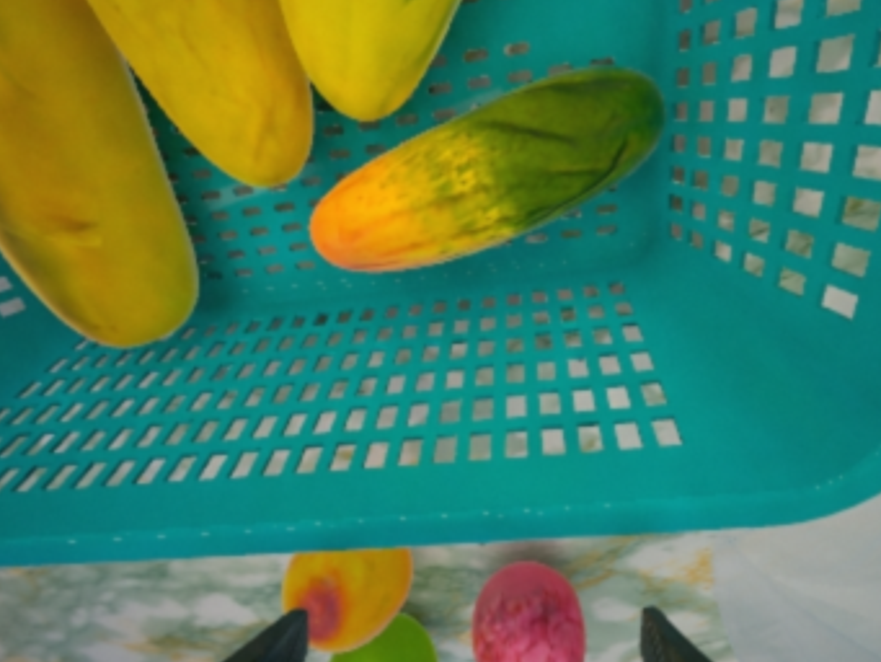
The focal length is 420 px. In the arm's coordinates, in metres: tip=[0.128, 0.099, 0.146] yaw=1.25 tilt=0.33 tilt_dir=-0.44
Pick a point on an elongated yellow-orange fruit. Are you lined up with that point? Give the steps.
Elongated yellow-orange fruit: at (47, 192)
Going straight down, the gripper lands at: (495, 380)
Gap right in the picture: about -0.139 m
Gap up in the picture: about 0.105 m
Picture right, in the arm's axes = (cos(yaw), sin(yaw)) = (cos(1.25), sin(1.25)) = (0.315, 0.949)
Picture up, in the arm's axes = (-sin(yaw), cos(yaw)) = (-0.949, 0.315)
Move = gap right * picture right + gap up * picture up = -0.139 * (0.315, 0.949) + 0.105 * (-0.949, 0.315) = (-0.143, -0.099) m
New position = tip + move = (0.128, 0.099) + (-0.143, -0.099) = (-0.015, 0.000) m
Distance to move = sqrt((-0.143)^2 + (-0.099)^2) = 0.174 m
Lined up (within 0.02 m)? 0.174 >= 0.02, so no
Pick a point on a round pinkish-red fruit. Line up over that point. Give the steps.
Round pinkish-red fruit: at (546, 645)
Going straight down, the gripper lands at: (495, 380)
Gap right in the picture: about 0.029 m
Gap up in the picture: about -0.128 m
Picture right, in the arm's axes = (cos(yaw), sin(yaw)) = (cos(1.25), sin(1.25)) = (0.315, 0.949)
Picture up, in the arm's axes = (-sin(yaw), cos(yaw)) = (-0.949, 0.315)
Move = gap right * picture right + gap up * picture up = 0.029 * (0.315, 0.949) + (-0.128) * (-0.949, 0.315) = (0.131, -0.013) m
New position = tip + move = (0.128, 0.099) + (0.131, -0.013) = (0.259, 0.086) m
Distance to move = sqrt(0.131^2 + (-0.013)^2) = 0.132 m
Lined up before moving (within 0.02 m)? 0.132 >= 0.02, so no
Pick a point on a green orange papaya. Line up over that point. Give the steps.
Green orange papaya: at (476, 166)
Going straight down, the gripper lands at: (495, 380)
Gap right in the picture: about -0.001 m
Gap up in the picture: about 0.115 m
Picture right, in the arm's axes = (cos(yaw), sin(yaw)) = (cos(1.25), sin(1.25)) = (0.315, 0.949)
Picture up, in the arm's axes = (-sin(yaw), cos(yaw)) = (-0.949, 0.315)
Move = gap right * picture right + gap up * picture up = -0.001 * (0.315, 0.949) + 0.115 * (-0.949, 0.315) = (-0.109, 0.035) m
New position = tip + move = (0.128, 0.099) + (-0.109, 0.035) = (0.019, 0.134) m
Distance to move = sqrt((-0.109)^2 + 0.035^2) = 0.114 m
Lined up before moving (within 0.02 m)? 0.114 >= 0.02, so no
